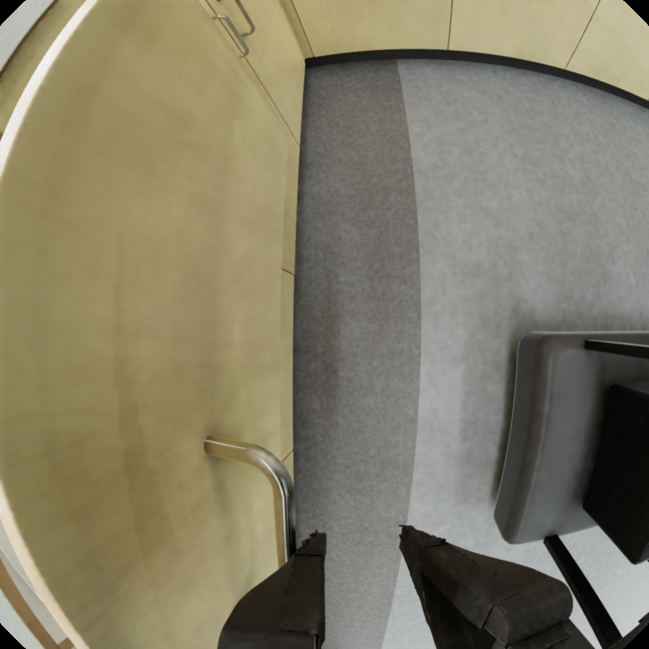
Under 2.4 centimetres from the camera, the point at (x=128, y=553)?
No
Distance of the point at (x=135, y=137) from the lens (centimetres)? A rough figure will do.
It's about 6 centimetres away.
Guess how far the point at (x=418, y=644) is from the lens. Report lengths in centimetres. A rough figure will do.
Around 74 centimetres.
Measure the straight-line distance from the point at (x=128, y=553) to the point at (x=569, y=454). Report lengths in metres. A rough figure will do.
I'd say 0.81 metres.
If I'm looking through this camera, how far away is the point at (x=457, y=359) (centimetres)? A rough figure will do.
77 centimetres.
